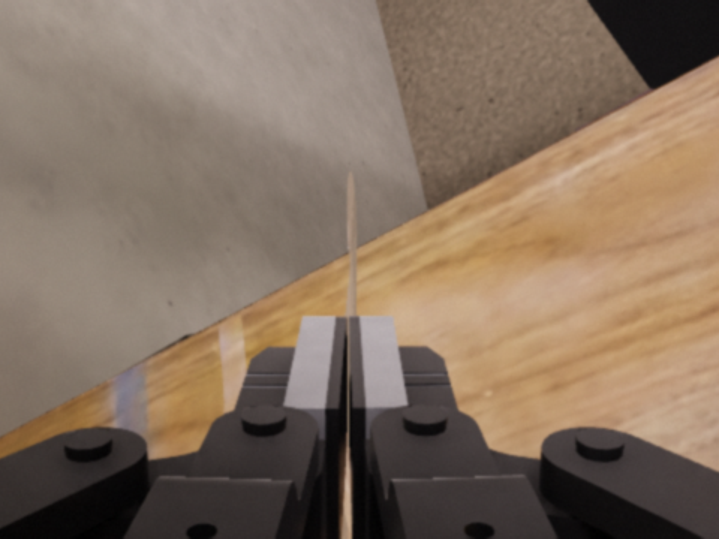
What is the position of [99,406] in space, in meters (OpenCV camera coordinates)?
(-0.118, 0.062, 0.449)

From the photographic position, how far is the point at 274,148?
119.1 cm

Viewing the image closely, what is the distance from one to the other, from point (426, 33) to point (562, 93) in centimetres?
31.5

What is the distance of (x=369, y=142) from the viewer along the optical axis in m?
1.454

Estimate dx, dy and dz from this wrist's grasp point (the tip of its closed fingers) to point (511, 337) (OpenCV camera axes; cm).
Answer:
(5.3, 0.5, 18.8)

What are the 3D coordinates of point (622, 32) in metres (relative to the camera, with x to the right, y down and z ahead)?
(0.172, -0.155, 0.650)

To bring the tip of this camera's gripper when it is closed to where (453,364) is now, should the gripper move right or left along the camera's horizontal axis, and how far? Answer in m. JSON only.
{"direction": "right", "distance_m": 0.034}

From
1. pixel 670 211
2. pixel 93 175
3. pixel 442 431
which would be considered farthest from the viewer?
pixel 93 175

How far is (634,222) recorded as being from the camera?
12.85 inches

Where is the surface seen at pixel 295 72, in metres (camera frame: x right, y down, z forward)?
(-0.086, -0.266, 1.344)

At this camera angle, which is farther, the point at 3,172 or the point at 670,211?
the point at 3,172

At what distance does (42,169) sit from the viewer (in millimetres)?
820

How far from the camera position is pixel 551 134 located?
1.451 meters

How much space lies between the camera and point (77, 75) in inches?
36.21

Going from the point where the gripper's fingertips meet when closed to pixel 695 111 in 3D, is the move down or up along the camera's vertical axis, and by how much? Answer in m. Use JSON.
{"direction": "up", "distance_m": 0.071}

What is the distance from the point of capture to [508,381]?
33.2 centimetres

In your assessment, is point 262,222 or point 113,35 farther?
point 262,222

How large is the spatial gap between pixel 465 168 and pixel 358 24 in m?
0.326

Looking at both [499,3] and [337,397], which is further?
[499,3]

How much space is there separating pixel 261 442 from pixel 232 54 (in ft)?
3.763

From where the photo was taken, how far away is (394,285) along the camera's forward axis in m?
0.375

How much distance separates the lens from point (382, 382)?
125mm

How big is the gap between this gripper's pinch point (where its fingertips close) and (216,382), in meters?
0.270

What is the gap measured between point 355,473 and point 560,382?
8.32 inches

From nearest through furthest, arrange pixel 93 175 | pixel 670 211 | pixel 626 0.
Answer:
pixel 670 211 → pixel 626 0 → pixel 93 175

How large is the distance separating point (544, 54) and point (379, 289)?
1215 mm

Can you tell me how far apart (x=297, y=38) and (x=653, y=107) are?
3.655ft
